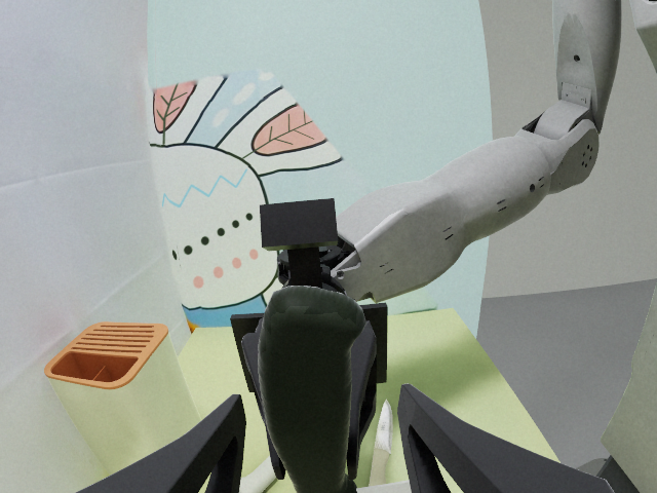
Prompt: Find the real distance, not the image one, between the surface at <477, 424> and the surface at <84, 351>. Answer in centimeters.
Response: Approximately 54.6cm.

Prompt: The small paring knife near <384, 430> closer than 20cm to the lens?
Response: Nope.

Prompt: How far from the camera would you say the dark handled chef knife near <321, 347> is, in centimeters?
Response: Approximately 9.9cm.

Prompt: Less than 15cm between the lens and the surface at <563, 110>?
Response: Nope.

